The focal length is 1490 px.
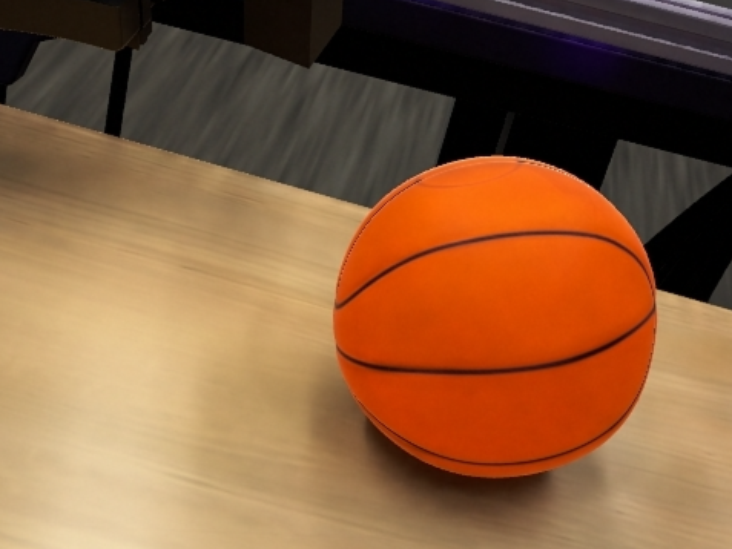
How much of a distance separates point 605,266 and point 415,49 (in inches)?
15.92

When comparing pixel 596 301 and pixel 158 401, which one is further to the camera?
pixel 158 401

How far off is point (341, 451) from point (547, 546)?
6.1 cm

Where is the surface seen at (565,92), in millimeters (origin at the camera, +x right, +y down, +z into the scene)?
(102, -93, 768)

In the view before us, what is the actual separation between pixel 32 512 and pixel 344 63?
0.450 m

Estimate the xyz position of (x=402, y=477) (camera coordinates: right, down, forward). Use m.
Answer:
(0.010, 0.056, 0.410)

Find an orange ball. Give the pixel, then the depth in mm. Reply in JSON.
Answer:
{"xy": [533, 307], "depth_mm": 369}

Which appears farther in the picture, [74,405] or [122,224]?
[122,224]

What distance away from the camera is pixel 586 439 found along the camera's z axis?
391 millimetres

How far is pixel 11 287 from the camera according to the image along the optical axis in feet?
1.455

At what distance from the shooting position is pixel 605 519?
416mm

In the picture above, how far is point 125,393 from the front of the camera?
0.413m

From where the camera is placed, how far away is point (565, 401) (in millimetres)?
377

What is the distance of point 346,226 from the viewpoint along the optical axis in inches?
20.69

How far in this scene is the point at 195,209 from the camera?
1.675ft

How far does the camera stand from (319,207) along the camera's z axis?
1.747 feet

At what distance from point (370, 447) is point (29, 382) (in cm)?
9.6

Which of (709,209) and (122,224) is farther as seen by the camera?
(709,209)
